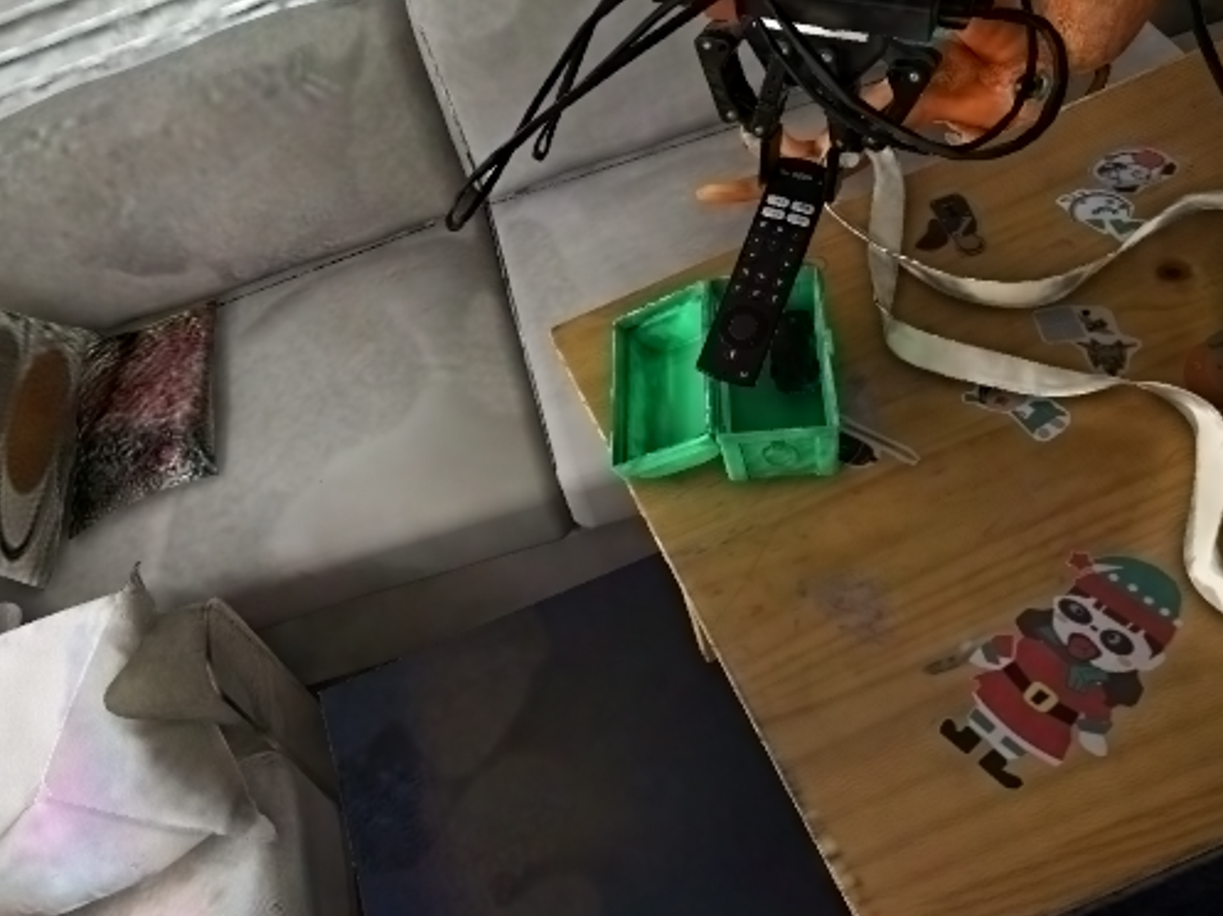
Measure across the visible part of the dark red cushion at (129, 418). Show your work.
Real size ≈ 21.7 cm
Edge pixels: (76, 418), (213, 418)
Size in pixels = 213 − 76 = 137 px
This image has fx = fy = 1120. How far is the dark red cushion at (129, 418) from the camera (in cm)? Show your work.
Depth = focal length × real size / size in pixels = 1120 × 21.7 / 137 = 177.4 cm
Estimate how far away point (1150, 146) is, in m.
0.85
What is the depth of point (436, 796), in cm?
121.3
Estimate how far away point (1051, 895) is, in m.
0.56
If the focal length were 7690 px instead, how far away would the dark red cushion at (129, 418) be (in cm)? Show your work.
Depth = focal length × real size / size in pixels = 7690 × 21.7 / 137 = 1218.1 cm
